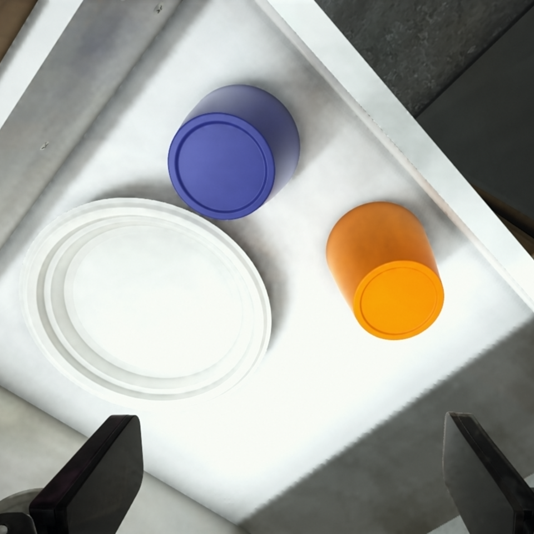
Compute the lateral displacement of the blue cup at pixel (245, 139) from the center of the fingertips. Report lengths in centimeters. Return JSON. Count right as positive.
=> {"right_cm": -2.5}
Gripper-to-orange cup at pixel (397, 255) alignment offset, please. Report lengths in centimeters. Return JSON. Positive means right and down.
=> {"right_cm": 5.4, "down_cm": -3.7}
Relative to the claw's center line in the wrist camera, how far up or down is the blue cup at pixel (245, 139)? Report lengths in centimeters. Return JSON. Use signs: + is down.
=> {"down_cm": -9.5}
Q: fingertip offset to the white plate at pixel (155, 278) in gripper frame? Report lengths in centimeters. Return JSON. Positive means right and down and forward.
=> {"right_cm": -10.5, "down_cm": -0.9, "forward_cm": 17.0}
